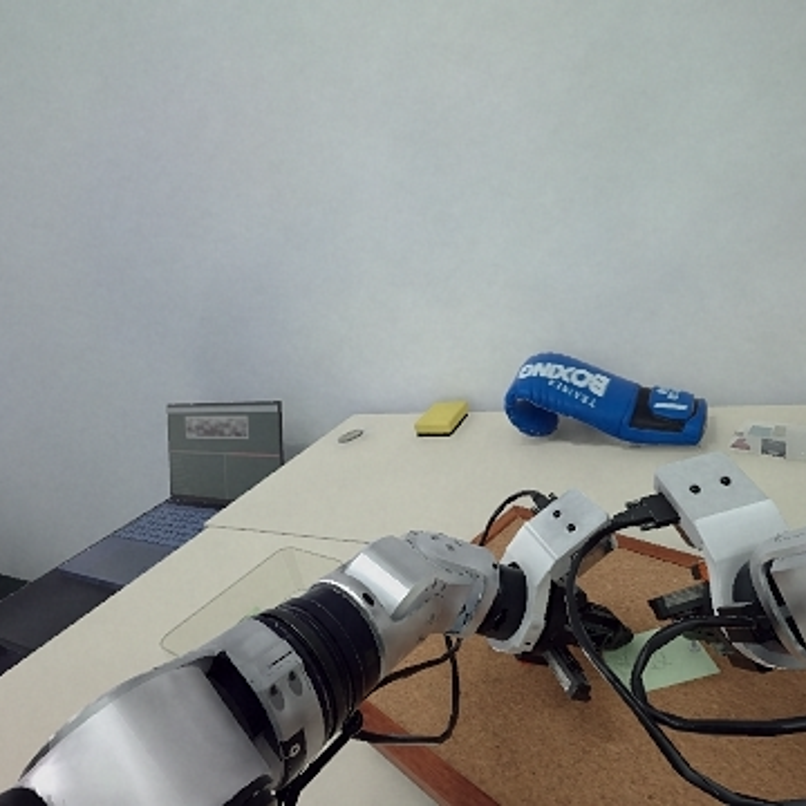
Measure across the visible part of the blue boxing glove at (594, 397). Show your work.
Real size ≈ 27.1 cm
Edge pixels: (508, 391), (707, 407)
Size in the image = √((707 − 508)² + (407 − 391)²) = 200 px
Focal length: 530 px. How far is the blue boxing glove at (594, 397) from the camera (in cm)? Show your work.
Distance from the camera = focal length × real size ÷ size in the image = 530 × 27.1 ÷ 200 = 71.8 cm
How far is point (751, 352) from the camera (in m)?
0.776
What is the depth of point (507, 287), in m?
0.890
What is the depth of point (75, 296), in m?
1.377
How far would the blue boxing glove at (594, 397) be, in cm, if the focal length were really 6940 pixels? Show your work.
Distance from the camera = focal length × real size ÷ size in the image = 6940 × 27.1 ÷ 200 = 940.4 cm
